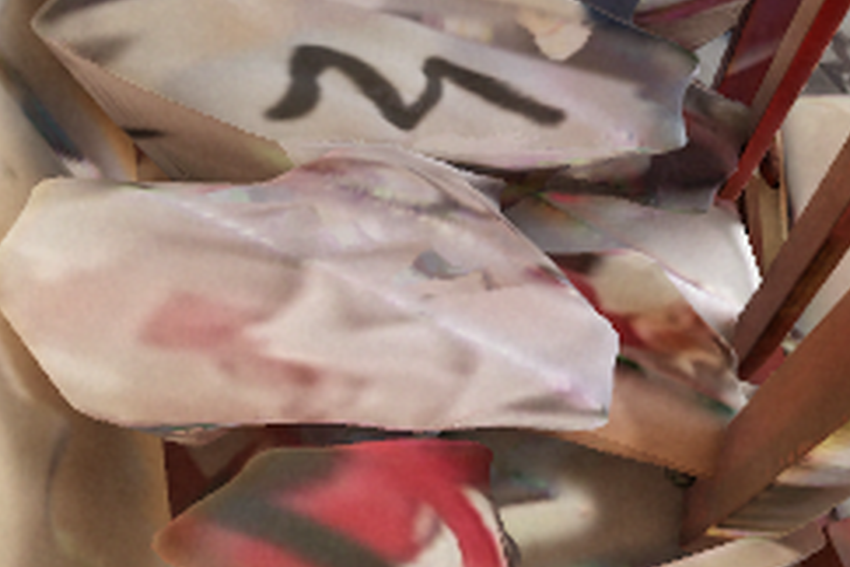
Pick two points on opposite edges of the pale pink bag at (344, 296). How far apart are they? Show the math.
Real size: about 22.5 cm
Edges: (7, 319), (569, 281)
Size in pixels = sqrt((569 - 7)^2 + (319 - 281)^2) = 563 px
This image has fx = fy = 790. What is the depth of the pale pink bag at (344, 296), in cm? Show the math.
Depth = focal length * real size / size in pixels = 790 * 22.5 / 563 = 31.6 cm
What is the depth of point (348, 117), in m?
0.340
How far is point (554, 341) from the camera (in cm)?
30.6
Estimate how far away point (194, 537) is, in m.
0.273
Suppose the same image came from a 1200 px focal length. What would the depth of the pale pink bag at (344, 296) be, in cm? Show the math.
Depth = focal length * real size / size in pixels = 1200 * 22.5 / 563 = 48.0 cm
